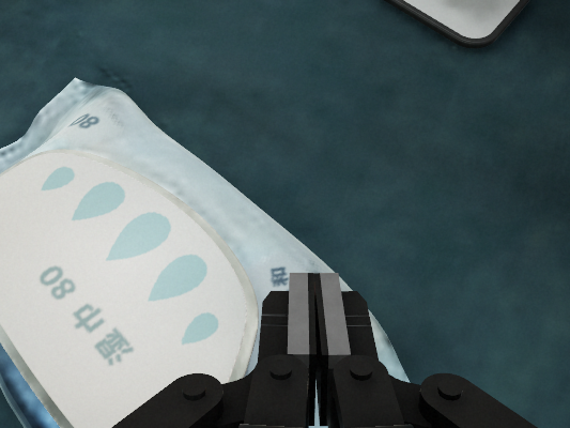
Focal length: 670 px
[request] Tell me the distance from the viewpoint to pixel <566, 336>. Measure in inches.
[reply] Approximately 10.7 in.
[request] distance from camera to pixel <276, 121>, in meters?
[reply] Approximately 0.314 m.
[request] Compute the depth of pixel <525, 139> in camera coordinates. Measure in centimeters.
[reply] Approximately 31.0 cm.
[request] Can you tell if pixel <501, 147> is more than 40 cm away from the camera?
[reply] No.
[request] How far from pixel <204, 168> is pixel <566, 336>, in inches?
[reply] Approximately 6.3 in.
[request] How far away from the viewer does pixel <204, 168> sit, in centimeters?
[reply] Approximately 24.7 cm.
